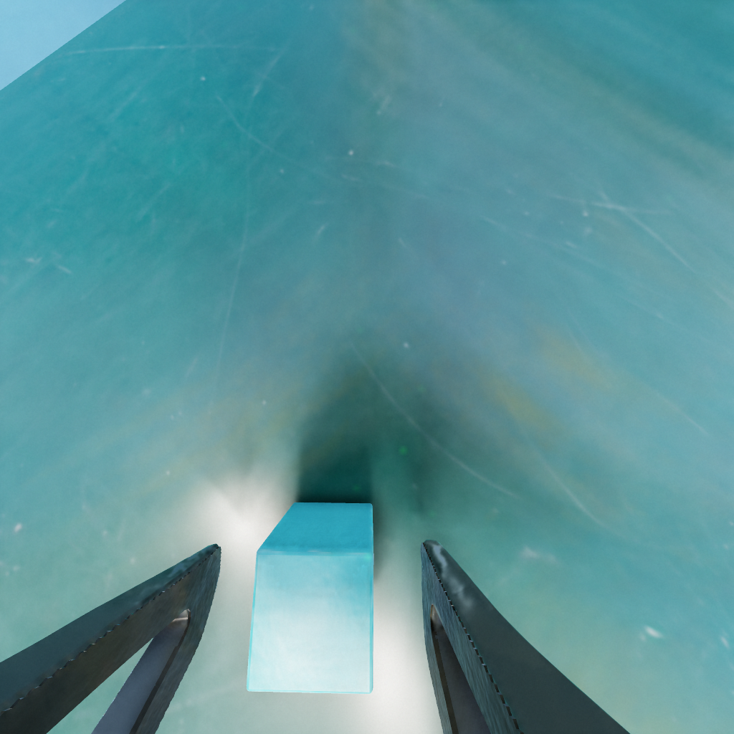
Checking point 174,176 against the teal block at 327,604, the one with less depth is the teal block at 327,604.
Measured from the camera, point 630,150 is 10.9 cm away.
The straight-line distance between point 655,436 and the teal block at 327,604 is 13.0 cm.
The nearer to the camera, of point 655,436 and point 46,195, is point 655,436.
